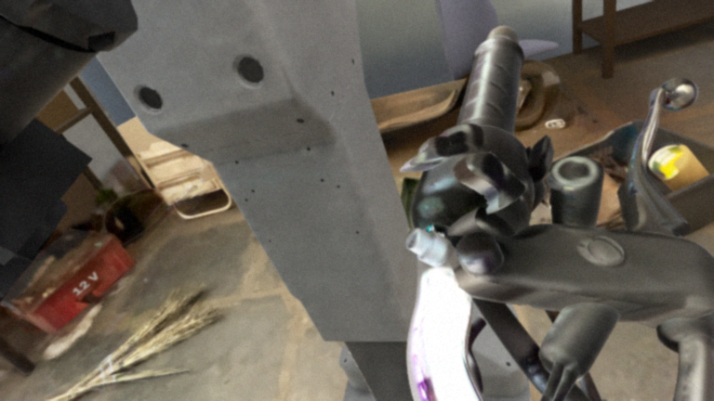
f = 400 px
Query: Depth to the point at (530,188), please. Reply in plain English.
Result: Relative to the camera, the point at (530,188) sits at a depth of 7 inches.
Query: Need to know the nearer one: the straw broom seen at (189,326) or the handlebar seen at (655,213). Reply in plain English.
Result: Comparing how far the straw broom seen at (189,326) and the handlebar seen at (655,213) are from the camera, the nearer is the handlebar.
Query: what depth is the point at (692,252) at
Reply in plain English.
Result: Seen from the camera, the point at (692,252) lies at a depth of 6 inches.
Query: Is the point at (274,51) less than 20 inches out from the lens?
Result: yes
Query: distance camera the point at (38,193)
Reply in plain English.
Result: The distance from the camera to the point at (38,193) is 5 inches.
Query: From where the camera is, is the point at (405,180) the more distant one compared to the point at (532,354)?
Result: yes
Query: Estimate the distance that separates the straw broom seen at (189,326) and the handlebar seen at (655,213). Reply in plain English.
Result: The straight-line distance between the straw broom seen at (189,326) and the handlebar seen at (655,213) is 80 inches.
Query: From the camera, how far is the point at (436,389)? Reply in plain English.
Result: The point at (436,389) is at a depth of 5 inches.
